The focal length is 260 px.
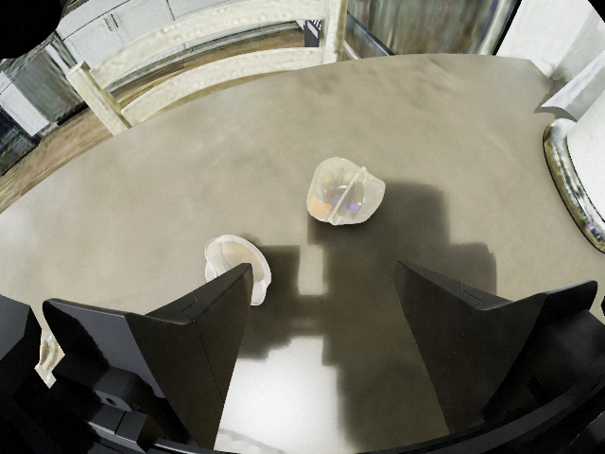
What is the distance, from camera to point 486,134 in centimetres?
20.6

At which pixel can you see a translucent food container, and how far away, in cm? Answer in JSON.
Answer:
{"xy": [330, 195], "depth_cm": 14.7}

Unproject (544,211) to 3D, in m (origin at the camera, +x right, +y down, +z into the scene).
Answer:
(0.226, -0.015, 0.174)

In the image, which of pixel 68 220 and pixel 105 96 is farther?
pixel 105 96

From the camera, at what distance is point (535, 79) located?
0.25 metres

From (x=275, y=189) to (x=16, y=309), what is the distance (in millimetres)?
172

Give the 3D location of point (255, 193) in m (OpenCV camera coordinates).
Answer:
(-0.034, -0.024, 0.190)

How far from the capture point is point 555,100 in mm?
185

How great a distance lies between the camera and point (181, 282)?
0.17 meters

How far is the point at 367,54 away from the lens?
0.72m

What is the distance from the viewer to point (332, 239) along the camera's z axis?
0.572 feet

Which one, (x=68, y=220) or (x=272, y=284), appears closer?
(x=272, y=284)

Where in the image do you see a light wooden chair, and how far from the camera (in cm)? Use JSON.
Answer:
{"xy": [105, 107], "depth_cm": 31.7}

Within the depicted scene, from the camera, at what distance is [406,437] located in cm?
12.3

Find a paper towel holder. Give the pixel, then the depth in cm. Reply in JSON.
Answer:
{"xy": [570, 190], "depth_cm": 16.3}

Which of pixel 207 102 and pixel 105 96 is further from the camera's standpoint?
pixel 105 96

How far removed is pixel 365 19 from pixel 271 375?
0.91m

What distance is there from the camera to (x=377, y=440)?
12.4cm

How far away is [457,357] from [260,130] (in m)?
0.21

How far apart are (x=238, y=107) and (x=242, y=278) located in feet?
0.63
